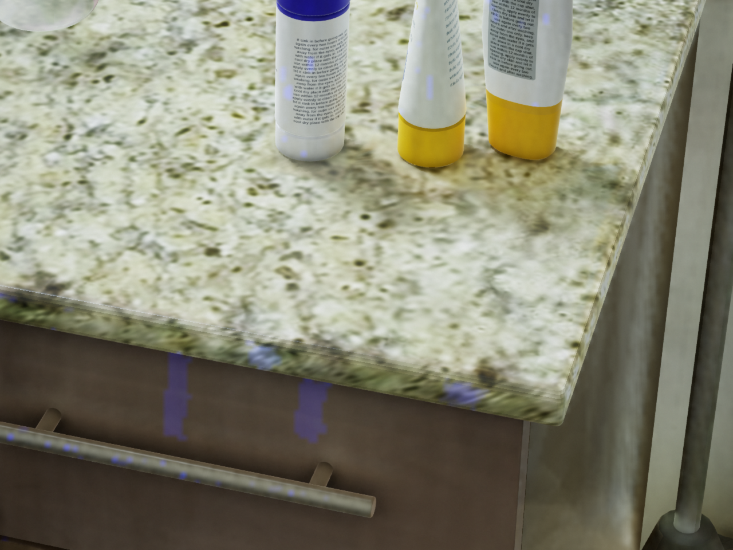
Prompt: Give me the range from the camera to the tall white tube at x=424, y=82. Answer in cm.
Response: 111.2 cm

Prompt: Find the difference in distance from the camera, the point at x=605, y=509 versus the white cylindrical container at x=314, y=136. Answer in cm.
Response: 34.5 cm

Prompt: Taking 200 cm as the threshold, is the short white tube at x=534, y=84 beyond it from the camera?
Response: no

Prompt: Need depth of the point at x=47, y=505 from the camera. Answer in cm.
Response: 115.8 cm

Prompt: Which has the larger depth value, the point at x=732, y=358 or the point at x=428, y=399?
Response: the point at x=732, y=358

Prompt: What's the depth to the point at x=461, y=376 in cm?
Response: 101.1 cm

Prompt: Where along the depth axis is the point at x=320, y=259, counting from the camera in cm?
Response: 107.8 cm

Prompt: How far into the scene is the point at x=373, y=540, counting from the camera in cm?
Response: 111.0 cm

